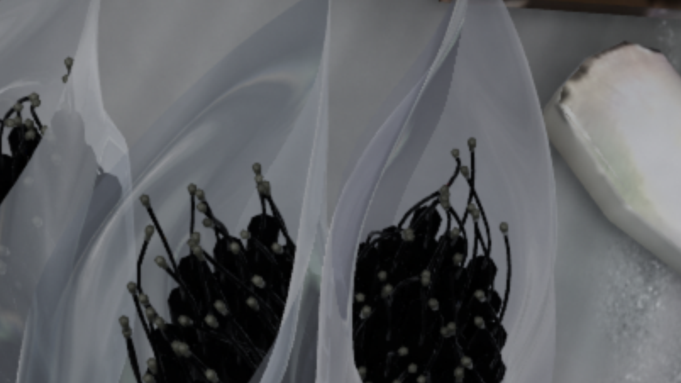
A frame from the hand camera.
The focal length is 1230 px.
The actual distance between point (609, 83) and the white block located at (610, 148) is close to twenty-seven millimetres.
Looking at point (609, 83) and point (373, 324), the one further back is point (609, 83).
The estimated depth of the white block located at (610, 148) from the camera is four hundred eighty-one millimetres.
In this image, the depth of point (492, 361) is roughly three hundred fifty-six millimetres.
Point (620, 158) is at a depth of four hundred eighty millimetres.
